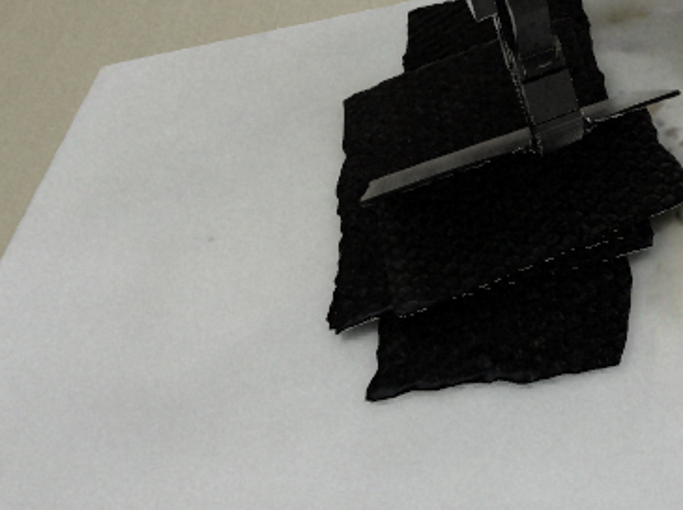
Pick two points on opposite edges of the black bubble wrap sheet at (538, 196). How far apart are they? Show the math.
True size: about 20.6 cm
Edge pixels: (383, 251), (666, 151)
Size in the image = sqrt((666 - 383)^2 + (251 - 151)^2) = 300 px
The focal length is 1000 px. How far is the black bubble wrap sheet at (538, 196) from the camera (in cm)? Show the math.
Distance from the camera = focal length * true size / size in the image = 1000 * 20.6 / 300 = 68.7 cm
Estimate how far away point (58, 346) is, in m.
0.734
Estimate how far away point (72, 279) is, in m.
0.787
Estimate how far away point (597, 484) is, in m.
0.531
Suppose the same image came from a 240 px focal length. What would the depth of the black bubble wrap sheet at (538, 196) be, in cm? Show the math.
Distance from the camera = focal length * true size / size in the image = 240 * 20.6 / 300 = 16.5 cm
